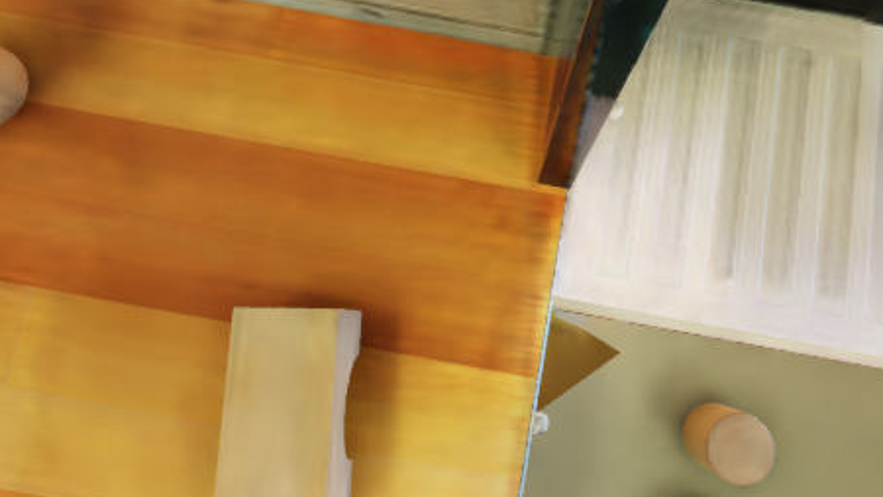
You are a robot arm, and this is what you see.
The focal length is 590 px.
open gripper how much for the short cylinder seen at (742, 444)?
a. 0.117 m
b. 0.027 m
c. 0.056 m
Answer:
b.
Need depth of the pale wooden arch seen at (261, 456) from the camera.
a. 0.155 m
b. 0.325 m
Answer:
a.
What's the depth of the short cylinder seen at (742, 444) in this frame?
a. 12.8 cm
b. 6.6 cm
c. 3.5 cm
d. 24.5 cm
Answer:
d.
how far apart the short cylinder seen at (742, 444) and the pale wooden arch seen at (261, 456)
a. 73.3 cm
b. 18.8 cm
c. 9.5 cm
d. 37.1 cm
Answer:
b.
